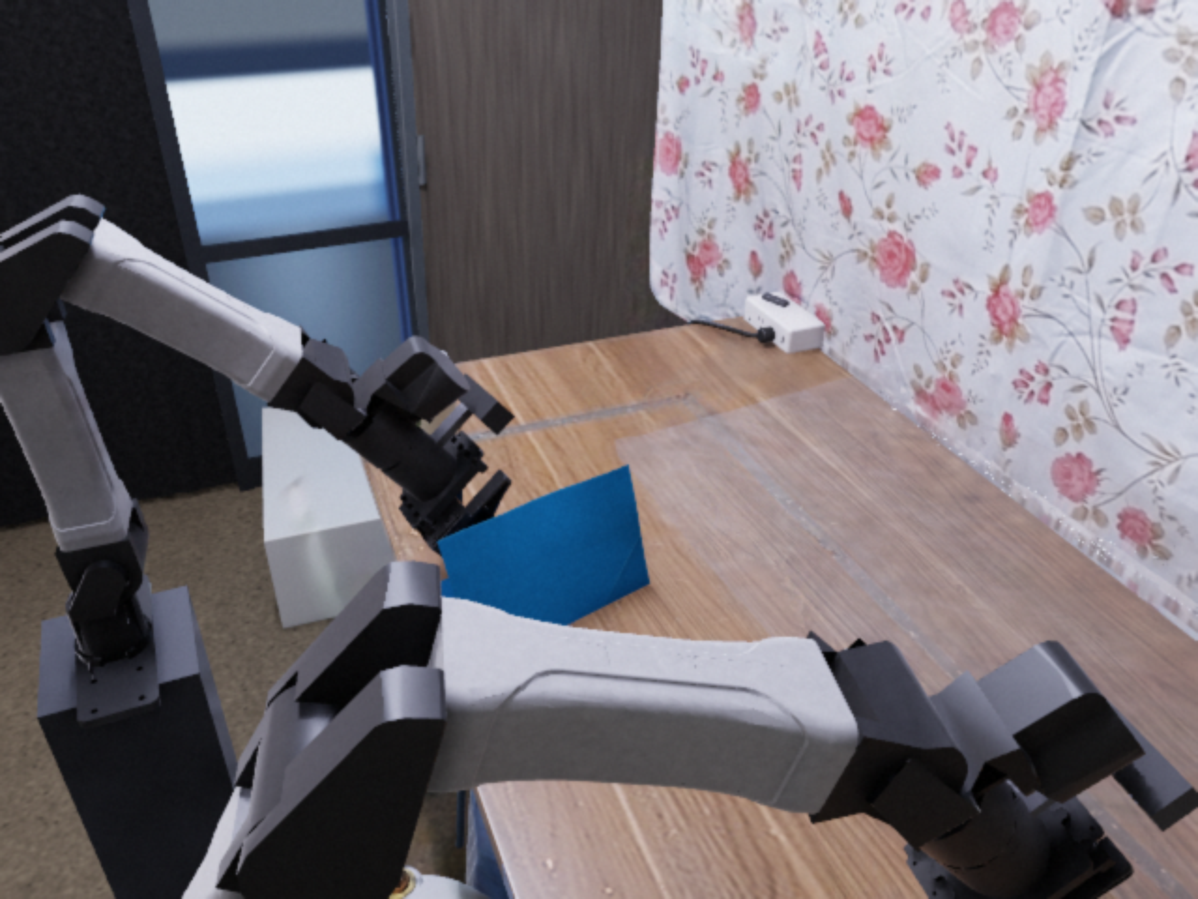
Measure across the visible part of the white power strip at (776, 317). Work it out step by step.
True size ≈ 14.7 cm
Edge pixels: (748, 297), (819, 348)
Size in pixels = sqrt((819 - 748)^2 + (348 - 297)^2) = 87 px
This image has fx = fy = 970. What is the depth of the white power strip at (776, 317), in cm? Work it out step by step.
Depth = focal length * true size / size in pixels = 970 * 14.7 / 87 = 163.9 cm
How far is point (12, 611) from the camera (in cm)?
224.9
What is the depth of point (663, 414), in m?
1.35
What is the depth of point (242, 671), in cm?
209.6
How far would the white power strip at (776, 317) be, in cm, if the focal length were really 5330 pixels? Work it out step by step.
Depth = focal length * true size / size in pixels = 5330 * 14.7 / 87 = 900.6 cm
